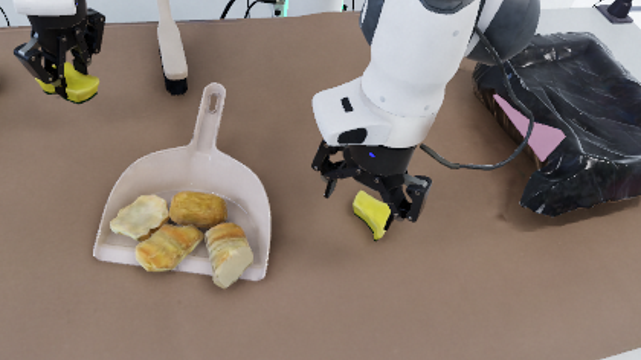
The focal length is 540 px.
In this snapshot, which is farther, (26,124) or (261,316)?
(26,124)

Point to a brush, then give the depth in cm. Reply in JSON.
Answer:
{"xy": [177, 83], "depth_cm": 90.3}

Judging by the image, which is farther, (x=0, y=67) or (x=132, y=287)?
(x=0, y=67)

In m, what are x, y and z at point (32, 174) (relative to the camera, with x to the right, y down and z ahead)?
(-0.419, -0.008, 0.765)

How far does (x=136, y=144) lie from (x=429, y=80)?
0.511 metres

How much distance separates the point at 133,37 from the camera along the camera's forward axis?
3.274ft

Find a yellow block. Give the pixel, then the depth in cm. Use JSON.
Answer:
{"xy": [77, 95], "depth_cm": 75.3}

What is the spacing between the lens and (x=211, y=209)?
733mm

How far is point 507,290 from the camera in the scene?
78.1 centimetres

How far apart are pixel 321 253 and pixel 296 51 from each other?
46.3cm

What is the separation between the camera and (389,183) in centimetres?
65.6

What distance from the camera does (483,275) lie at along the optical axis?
2.594 ft

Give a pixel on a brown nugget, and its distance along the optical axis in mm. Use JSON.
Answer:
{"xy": [202, 211], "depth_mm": 729}

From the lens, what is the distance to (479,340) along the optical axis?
2.370 feet

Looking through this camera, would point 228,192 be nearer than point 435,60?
No

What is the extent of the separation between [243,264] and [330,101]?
261 mm

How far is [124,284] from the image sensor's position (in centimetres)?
68.3

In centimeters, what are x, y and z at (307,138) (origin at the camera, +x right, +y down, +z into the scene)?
(-2.2, -7.1, 90.7)

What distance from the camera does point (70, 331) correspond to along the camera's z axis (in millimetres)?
633

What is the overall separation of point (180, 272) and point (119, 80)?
39.9cm
